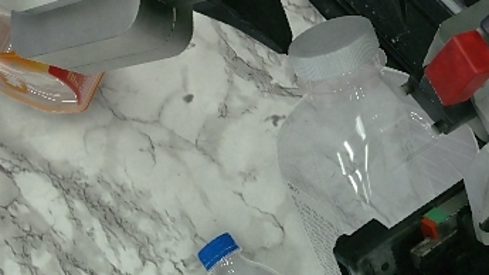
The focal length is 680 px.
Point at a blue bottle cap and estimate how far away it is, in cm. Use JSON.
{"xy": [203, 255], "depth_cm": 51.8}
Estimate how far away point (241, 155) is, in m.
0.58
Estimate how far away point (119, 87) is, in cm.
60.8
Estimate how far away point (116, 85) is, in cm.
60.9
